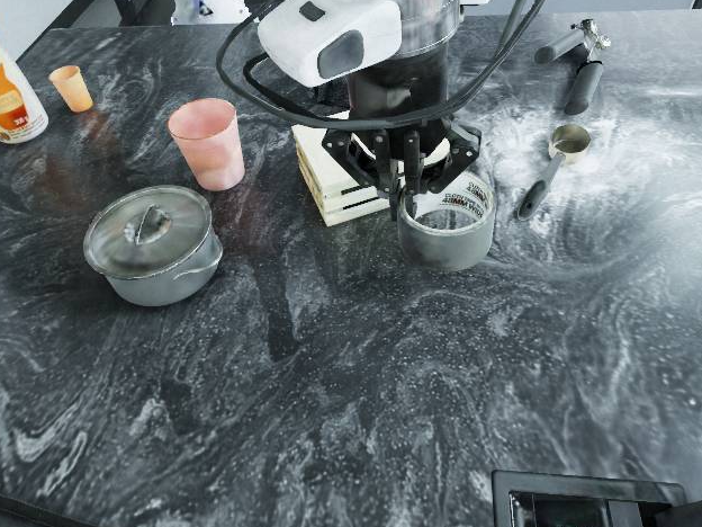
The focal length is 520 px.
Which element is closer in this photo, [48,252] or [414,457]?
[414,457]

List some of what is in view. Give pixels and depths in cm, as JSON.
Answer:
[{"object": "large pinkish-red cup", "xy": [204, 154], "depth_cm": 56.4}, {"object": "measuring scoop", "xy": [574, 139], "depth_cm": 60.4}, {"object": "small silver pot", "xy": [200, 262], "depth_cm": 50.0}, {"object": "small orange cup", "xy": [77, 100], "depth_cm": 73.3}]

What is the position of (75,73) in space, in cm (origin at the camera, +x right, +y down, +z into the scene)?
(-38.8, -26.8, 73.8)

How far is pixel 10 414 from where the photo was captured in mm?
450

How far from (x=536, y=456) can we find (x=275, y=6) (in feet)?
3.96

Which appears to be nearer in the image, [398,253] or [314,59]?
[314,59]

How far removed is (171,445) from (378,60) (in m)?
0.33

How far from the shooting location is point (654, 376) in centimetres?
42.7

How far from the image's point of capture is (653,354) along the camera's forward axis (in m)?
0.44

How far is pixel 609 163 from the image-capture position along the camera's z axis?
0.59 metres

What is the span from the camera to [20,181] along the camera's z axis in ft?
2.16

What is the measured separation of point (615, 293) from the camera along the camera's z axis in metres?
0.48

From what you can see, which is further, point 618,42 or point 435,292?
point 618,42

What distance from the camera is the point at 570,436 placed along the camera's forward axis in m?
0.40

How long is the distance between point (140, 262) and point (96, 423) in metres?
0.14

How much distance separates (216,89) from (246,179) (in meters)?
0.21

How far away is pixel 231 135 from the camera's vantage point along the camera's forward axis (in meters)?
0.57

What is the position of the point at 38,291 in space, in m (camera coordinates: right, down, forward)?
(-0.322, 0.028, 0.538)
